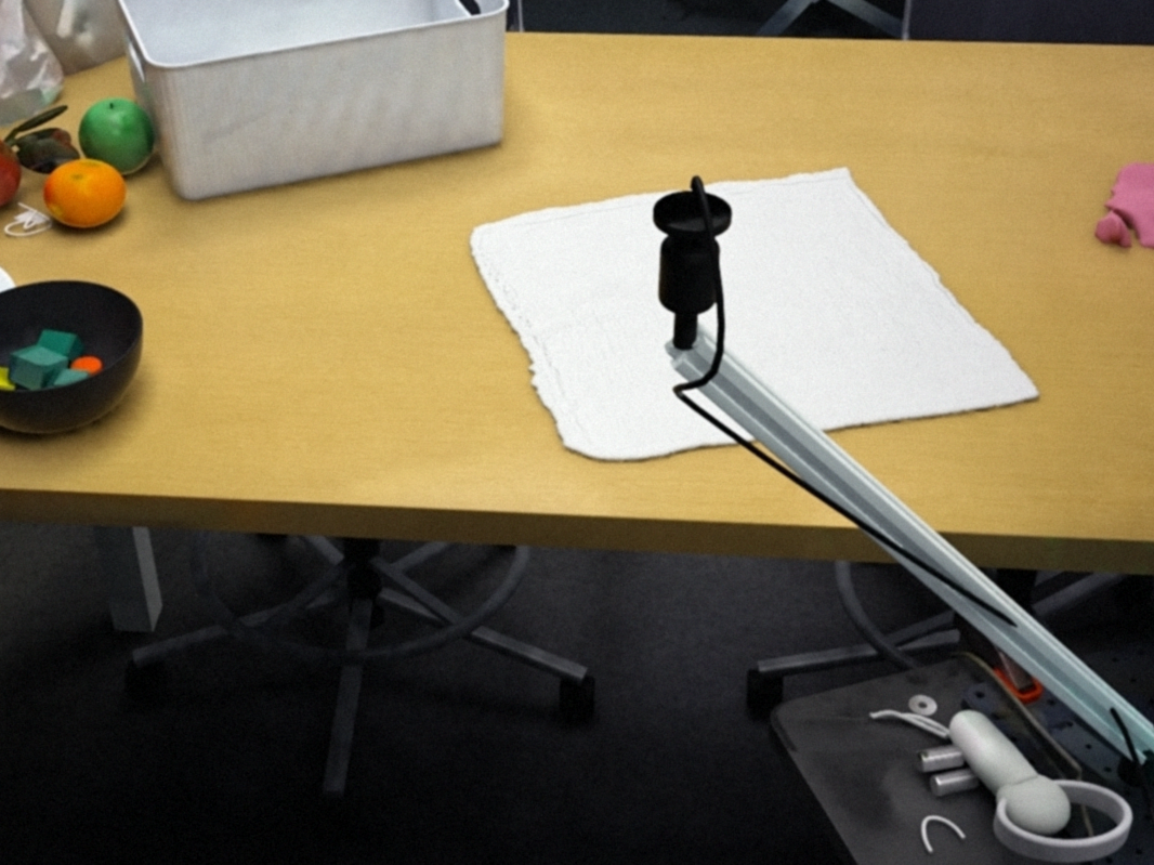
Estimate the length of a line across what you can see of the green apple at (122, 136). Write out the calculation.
Actual size ≈ 7.9 cm
Edge pixels: (82, 117), (152, 150)
Size in pixels = sqrt((152 - 82)^2 + (150 - 117)^2) = 77 px
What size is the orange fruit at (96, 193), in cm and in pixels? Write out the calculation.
Actual size ≈ 8.2 cm
Edge pixels: (43, 193), (126, 193)
Size in pixels = 126 - 43 = 83 px
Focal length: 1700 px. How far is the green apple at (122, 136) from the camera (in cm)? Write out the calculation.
Depth = focal length * actual size / size in pixels = 1700 * 7.9 / 77 = 174.4 cm
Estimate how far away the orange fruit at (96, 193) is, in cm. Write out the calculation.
Depth = focal length * actual size / size in pixels = 1700 * 8.2 / 83 = 168.0 cm
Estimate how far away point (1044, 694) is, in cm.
137.5
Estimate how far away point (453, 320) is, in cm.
158.6
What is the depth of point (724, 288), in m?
1.613
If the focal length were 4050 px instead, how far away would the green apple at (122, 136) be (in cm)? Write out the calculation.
Depth = focal length * actual size / size in pixels = 4050 * 7.9 / 77 = 415.5 cm
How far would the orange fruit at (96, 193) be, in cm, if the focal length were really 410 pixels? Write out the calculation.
Depth = focal length * actual size / size in pixels = 410 * 8.2 / 83 = 40.5 cm
